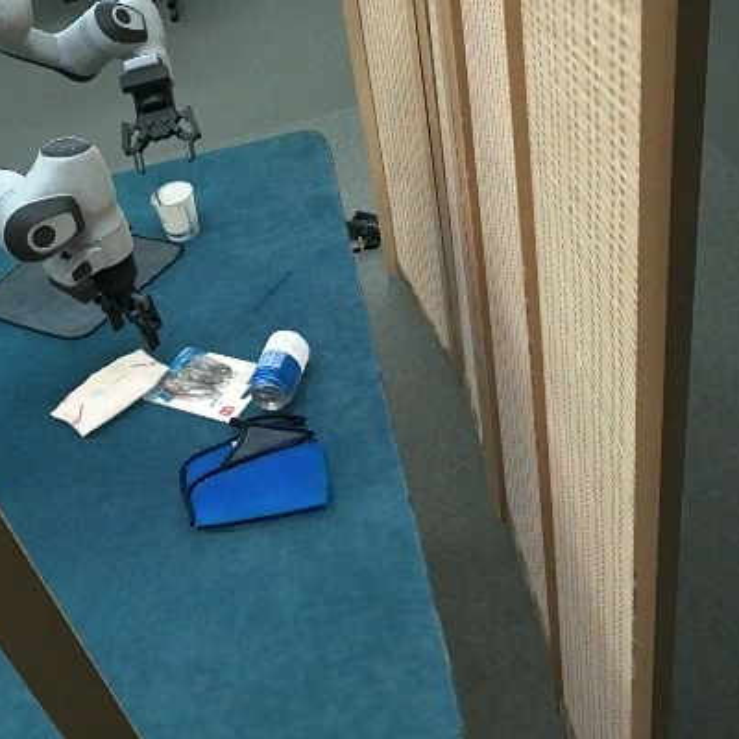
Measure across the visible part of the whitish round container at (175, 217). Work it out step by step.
Real size ≈ 11.0 cm
Opposite edges: (169, 182), (179, 241)
Size in pixels = sqrt((179 - 169)^2 + (241 - 182)^2) = 60 px
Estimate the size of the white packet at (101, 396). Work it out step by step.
Real size ≈ 16.8 cm
Opposite edges: (68, 422), (153, 358)
Size in pixels = sqrt((153 - 68)^2 + (422 - 358)^2) = 106 px
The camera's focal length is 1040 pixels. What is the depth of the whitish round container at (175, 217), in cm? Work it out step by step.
Depth = focal length * real size / size in pixels = 1040 * 11.0 / 60 = 190.7 cm
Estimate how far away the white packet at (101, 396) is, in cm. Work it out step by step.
Depth = focal length * real size / size in pixels = 1040 * 16.8 / 106 = 164.8 cm
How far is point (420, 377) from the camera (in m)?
2.513
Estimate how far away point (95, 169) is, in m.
1.384
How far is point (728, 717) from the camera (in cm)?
171.1
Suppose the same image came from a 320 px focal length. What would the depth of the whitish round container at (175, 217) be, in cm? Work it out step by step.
Depth = focal length * real size / size in pixels = 320 * 11.0 / 60 = 58.7 cm
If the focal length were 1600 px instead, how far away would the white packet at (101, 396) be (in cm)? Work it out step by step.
Depth = focal length * real size / size in pixels = 1600 * 16.8 / 106 = 253.6 cm
